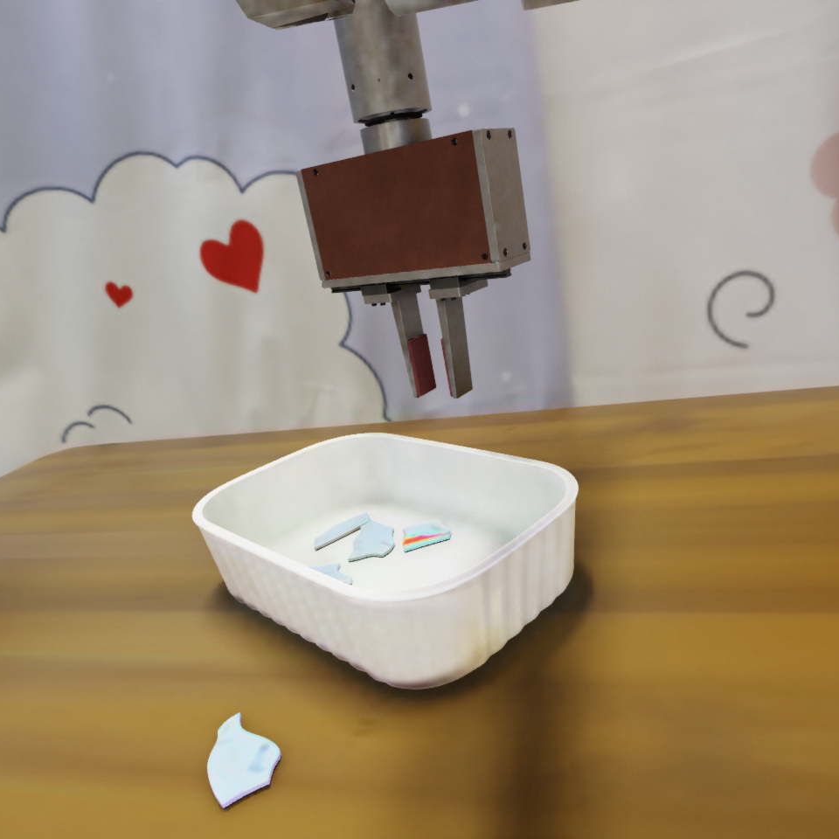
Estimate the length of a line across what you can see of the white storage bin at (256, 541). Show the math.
Physical size ≈ 22.8 cm
Edge pixels: (196, 524), (563, 591)
Size in pixels = √((563 - 196)² + (591 - 524)²) = 373 px
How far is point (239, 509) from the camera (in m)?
0.491
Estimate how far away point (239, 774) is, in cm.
30.7
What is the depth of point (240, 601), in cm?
44.5
